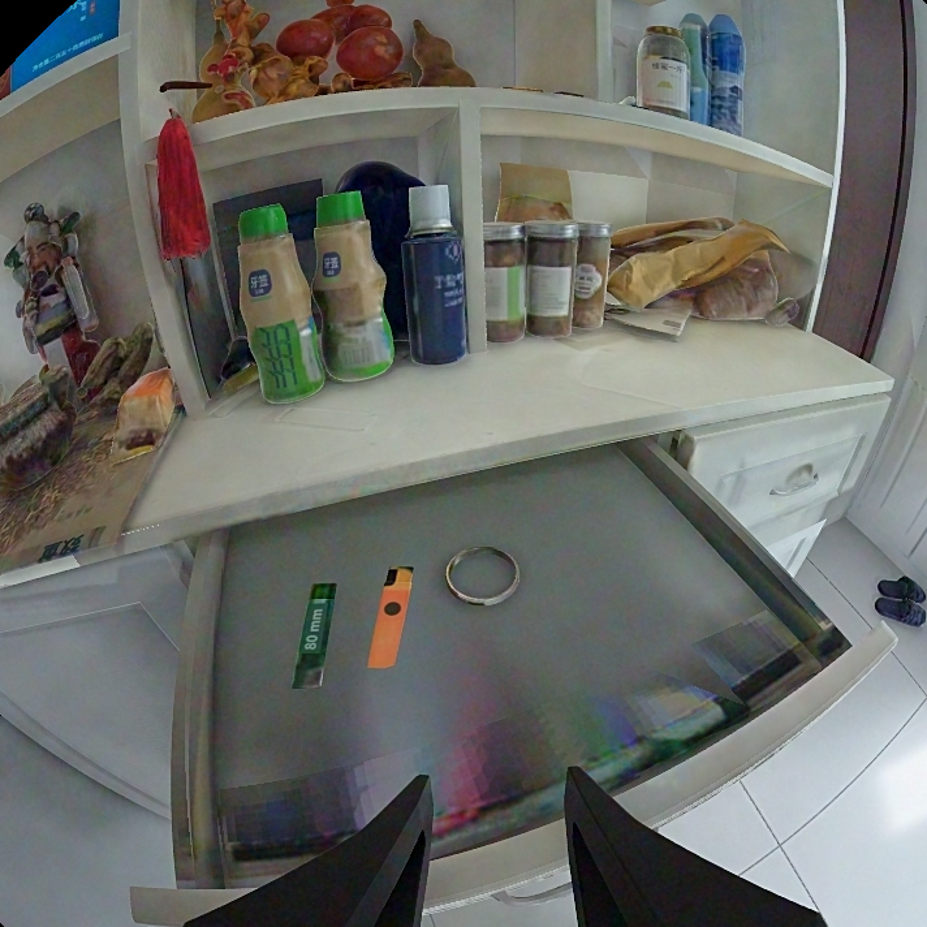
- Could you work out how far sideways the hand has to go to line up with the orange lighter at 388,616?
- Around 68mm to the left.
- For the green capped bottle at 356,310, give the up-or-down offset from the gripper's boresight in the wrist image.
- Approximately 191mm up.
- fingertips to the orange lighter at 388,616, forward component along the tool axis only?
- 164mm or so.
- Please report the distance between the fingertips and the spot at pixel 76,573.
- I'd put it at 345mm.
